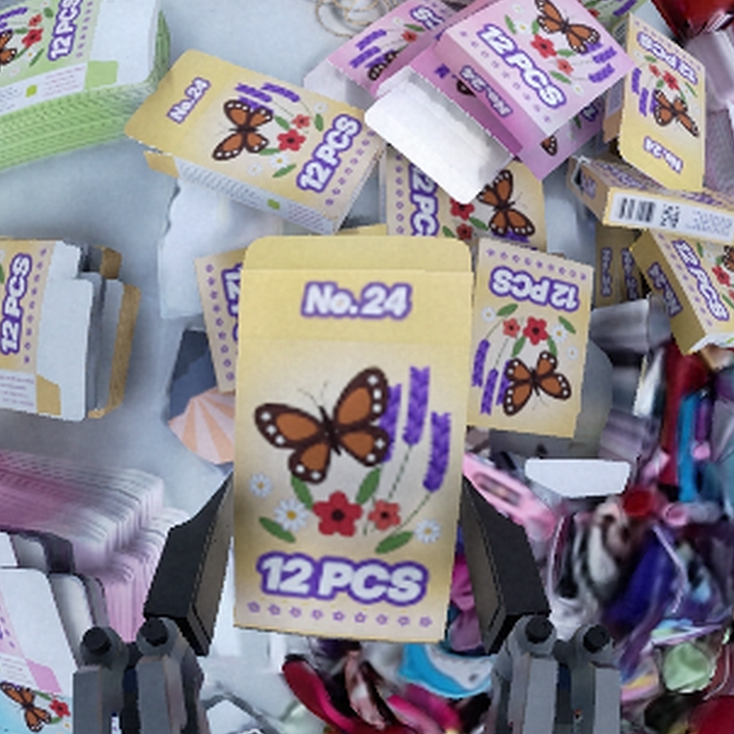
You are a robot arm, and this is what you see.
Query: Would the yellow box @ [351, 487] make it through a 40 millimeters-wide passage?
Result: No
